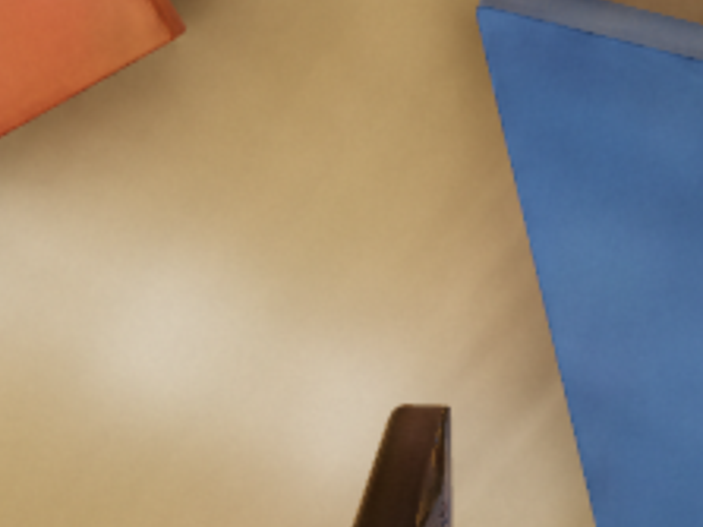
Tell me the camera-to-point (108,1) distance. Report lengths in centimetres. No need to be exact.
Looks like 17cm.
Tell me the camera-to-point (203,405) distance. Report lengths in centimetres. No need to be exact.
Looks like 23cm.
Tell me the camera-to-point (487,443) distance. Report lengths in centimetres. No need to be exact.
Looks like 23cm.
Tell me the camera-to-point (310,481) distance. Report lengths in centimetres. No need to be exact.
Looks like 23cm.
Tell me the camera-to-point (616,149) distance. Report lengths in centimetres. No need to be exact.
Looks like 17cm.
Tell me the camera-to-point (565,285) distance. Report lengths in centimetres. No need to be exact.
Looks like 18cm.
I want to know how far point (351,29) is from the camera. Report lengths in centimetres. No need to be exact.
I'd estimate 21cm.
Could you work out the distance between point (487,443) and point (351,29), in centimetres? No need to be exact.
Estimated: 8cm.
